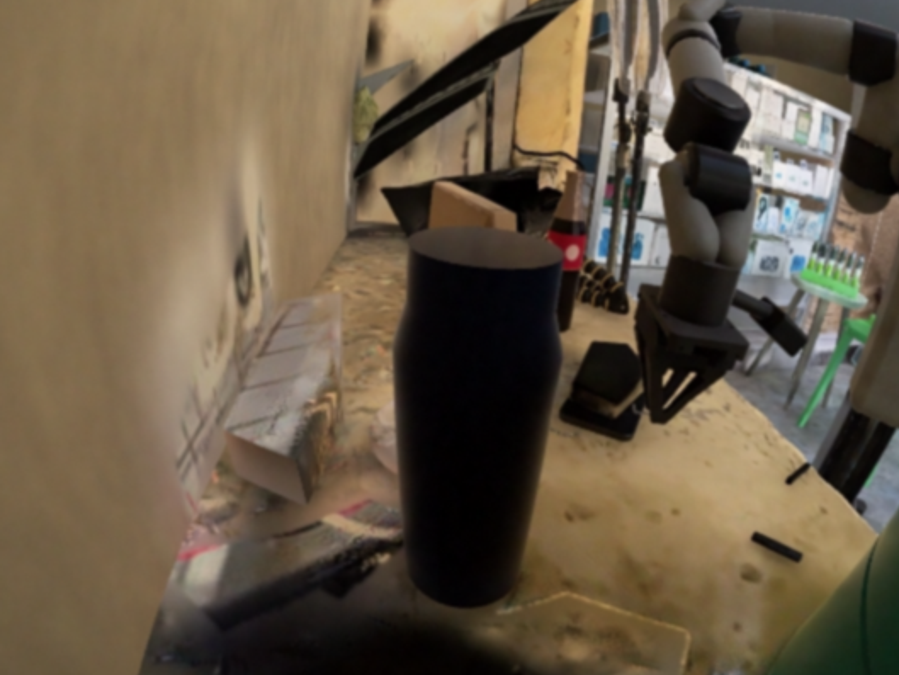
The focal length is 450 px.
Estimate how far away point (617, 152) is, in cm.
81.7
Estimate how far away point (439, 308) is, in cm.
16.2
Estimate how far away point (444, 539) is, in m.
0.202
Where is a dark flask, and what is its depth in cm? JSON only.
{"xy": [471, 335], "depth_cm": 16.2}
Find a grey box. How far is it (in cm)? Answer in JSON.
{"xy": [286, 427], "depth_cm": 29.5}
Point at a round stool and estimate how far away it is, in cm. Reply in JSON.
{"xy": [823, 305], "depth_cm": 134.7}
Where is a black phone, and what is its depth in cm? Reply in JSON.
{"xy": [626, 425], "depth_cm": 41.1}
